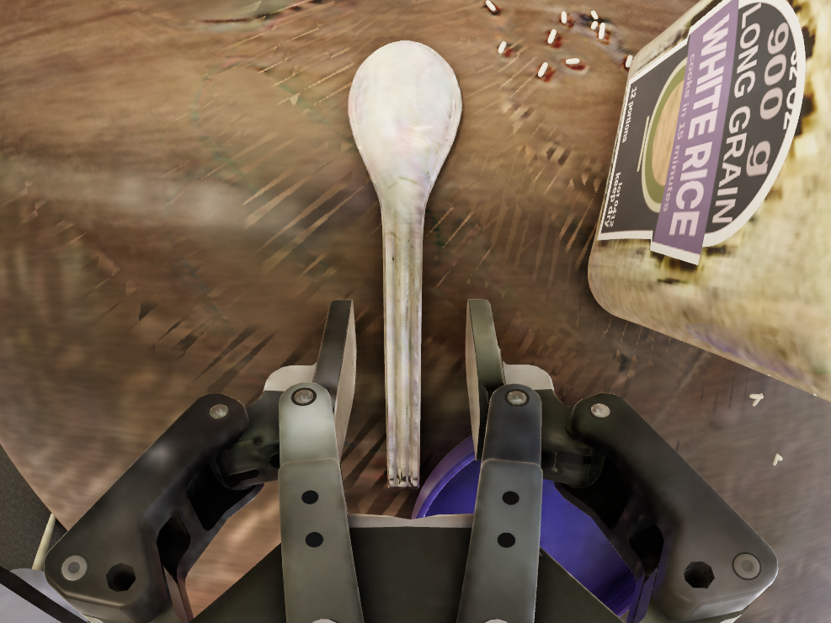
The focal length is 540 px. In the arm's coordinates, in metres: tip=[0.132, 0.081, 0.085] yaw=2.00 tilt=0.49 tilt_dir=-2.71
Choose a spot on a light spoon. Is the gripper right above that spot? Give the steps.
Light spoon: at (410, 85)
Going straight down, the gripper lands at: (411, 318)
Gap right in the image ≈ 0.000 m
Gap up in the image ≈ 0.075 m
Image right, in the arm's axes = (cos(yaw), sin(yaw)) = (cos(2.00), sin(2.00)) = (-0.416, 0.909)
Image up, in the arm's axes = (-sin(yaw), cos(yaw)) = (-0.909, -0.416)
Move = gap right * image right + gap up * image up = 0.000 * (-0.416, 0.909) + 0.075 * (-0.909, -0.416) = (-0.068, -0.031) m
New position = tip + move = (0.132, 0.081) + (-0.068, -0.031) = (0.064, 0.050) m
Length of the move = sqrt((-0.068)^2 + (-0.031)^2) = 0.075 m
Lined up (within 0.02 m)? 0.075 >= 0.02, so no
